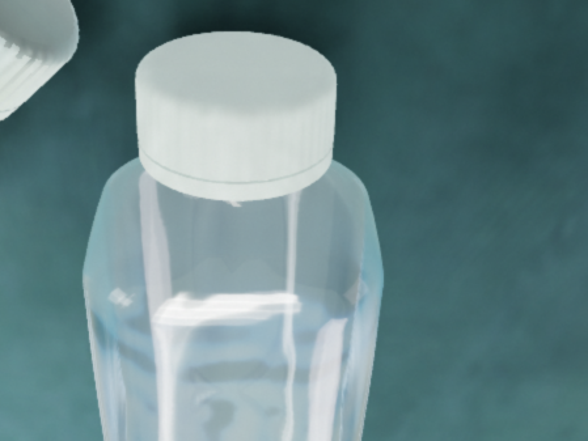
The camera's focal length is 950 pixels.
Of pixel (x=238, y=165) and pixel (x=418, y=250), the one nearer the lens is pixel (x=238, y=165).
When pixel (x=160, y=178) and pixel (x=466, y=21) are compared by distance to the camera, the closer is pixel (x=160, y=178).
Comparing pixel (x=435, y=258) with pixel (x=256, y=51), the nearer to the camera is pixel (x=256, y=51).
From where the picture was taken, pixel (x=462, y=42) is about 17.8 cm away.
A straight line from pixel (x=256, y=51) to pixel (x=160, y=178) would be 2.7 cm long.
